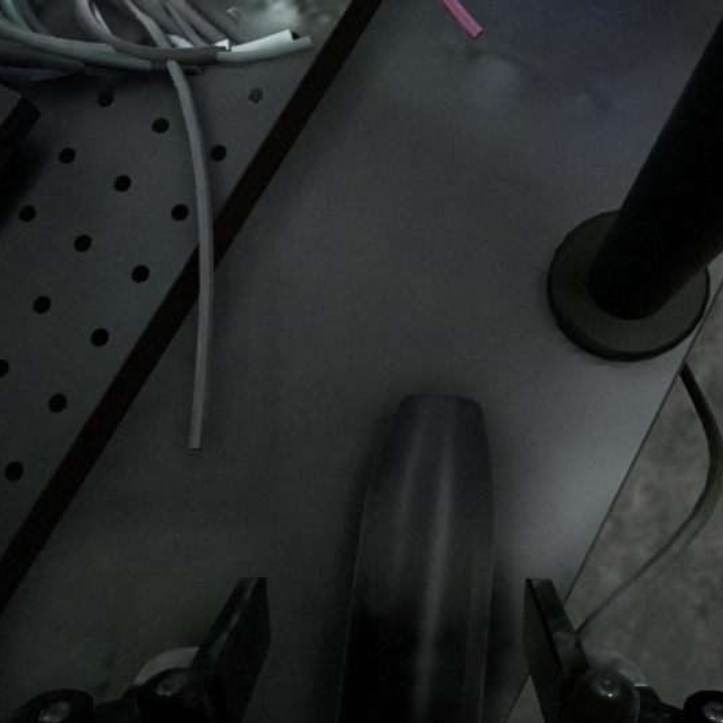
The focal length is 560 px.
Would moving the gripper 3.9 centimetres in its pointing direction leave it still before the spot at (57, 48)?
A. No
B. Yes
B
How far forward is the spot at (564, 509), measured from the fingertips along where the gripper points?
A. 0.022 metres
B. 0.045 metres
A
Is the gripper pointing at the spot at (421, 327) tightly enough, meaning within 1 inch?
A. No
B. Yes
A
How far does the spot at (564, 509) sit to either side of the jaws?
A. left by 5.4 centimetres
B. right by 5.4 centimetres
B
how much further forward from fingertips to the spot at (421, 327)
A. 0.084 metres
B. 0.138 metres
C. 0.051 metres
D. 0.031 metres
C
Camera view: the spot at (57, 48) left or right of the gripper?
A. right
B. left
B
